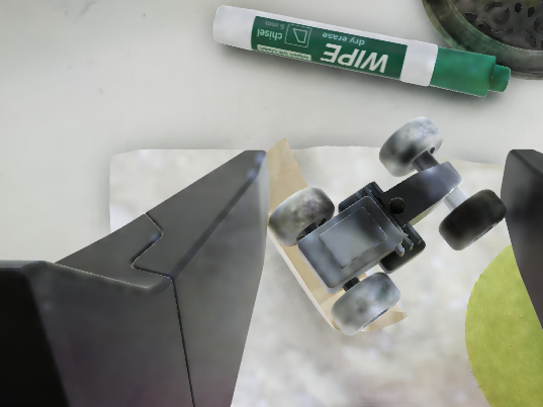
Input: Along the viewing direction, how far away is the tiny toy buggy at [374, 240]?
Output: Maybe 97 mm.
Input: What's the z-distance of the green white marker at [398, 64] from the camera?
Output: 231 mm from the camera.
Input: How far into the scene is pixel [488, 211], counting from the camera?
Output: About 97 mm from the camera.
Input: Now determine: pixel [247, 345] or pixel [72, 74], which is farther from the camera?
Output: Farther: pixel [72, 74]
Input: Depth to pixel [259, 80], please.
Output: About 251 mm.
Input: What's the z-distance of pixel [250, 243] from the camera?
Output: Somewhere near 91 mm.
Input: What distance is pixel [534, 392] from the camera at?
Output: Estimated at 134 mm.
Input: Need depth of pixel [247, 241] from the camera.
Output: I'd say 89 mm.
